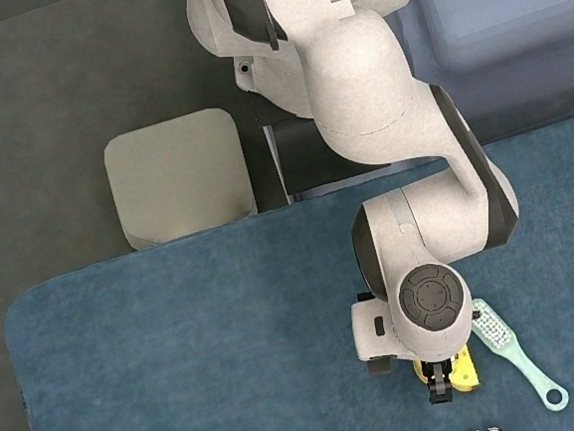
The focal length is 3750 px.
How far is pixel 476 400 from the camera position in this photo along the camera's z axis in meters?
4.382

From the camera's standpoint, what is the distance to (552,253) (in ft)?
14.474

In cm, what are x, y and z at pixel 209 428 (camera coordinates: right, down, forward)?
(-9.1, 24.9, 439.0)

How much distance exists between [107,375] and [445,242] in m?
0.559

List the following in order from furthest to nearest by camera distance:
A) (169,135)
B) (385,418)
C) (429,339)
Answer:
(169,135) → (385,418) → (429,339)

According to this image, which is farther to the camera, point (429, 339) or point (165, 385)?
point (165, 385)

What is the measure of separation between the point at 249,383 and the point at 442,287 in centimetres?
48.5

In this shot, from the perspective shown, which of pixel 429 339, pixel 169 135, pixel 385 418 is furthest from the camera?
pixel 169 135

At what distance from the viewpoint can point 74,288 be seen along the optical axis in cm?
442.9

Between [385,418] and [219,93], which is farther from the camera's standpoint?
[219,93]

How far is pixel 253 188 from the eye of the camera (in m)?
5.221

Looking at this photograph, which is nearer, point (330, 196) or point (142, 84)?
point (330, 196)

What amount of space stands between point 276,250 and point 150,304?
0.528 ft

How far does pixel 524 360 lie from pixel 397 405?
0.158m

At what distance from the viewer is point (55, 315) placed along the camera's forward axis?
4424mm

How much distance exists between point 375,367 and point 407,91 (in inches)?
16.98

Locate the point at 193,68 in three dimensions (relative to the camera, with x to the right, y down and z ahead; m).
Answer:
(-0.131, -0.207, 5.258)

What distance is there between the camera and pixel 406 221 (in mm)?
4025

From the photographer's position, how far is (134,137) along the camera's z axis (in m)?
5.140

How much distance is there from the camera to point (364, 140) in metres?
3.839

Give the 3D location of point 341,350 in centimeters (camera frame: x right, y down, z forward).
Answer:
(6.4, 15.9, 440.1)

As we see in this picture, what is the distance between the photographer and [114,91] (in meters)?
5.257

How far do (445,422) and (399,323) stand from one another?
395 mm
